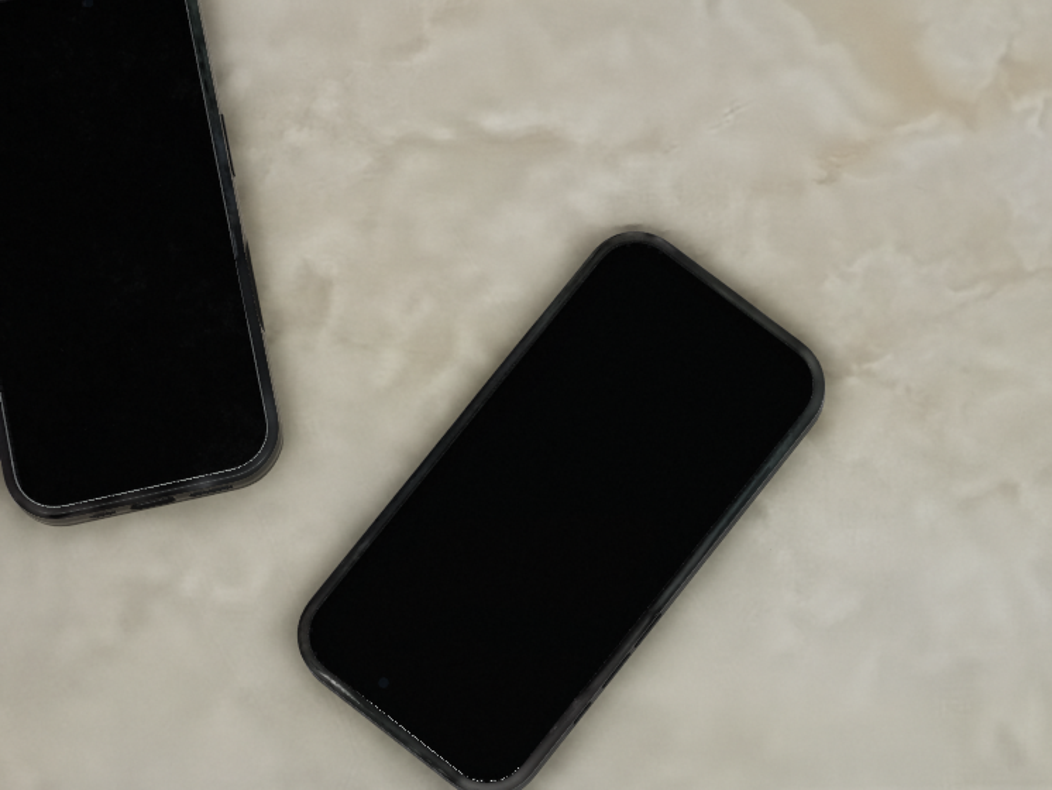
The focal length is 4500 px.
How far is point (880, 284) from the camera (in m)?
1.23
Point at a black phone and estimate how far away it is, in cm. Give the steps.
Location: (473, 653)
Opposite edges: (393, 720), (728, 299)
Apparent size = sqrt((728 - 393)^2 + (720 - 299)^2) = 538 px
Actual size ≈ 14.5 cm
Distance = focal length * actual size / apparent size = 4500 * 14.5 / 538 = 121.3 cm
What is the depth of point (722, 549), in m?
1.22
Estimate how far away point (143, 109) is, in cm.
123.7
